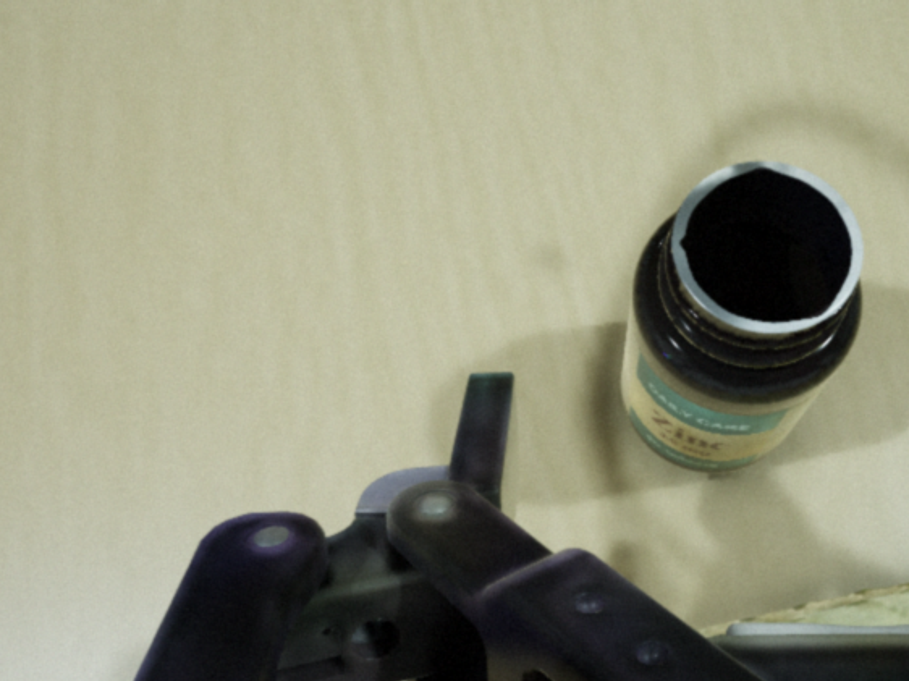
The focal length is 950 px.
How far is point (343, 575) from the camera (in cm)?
11.2
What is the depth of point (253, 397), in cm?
25.6
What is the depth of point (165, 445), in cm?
25.2
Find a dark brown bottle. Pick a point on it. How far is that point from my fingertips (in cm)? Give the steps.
Where the fingertips would meet: at (746, 392), depth: about 17.1 cm
Dark brown bottle: at (710, 380), depth: about 18.5 cm
Forward = object depth - fingertip depth = 18.5 - 17.1 = 1.4 cm
Right of the fingertips: about -0.4 cm
Down from the fingertips: about -0.2 cm
Total distance = sqrt(forward^2 + right^2 + down^2) = sqrt(1.4^2 + (-0.4)^2 + (-0.2)^2) = 1.5 cm
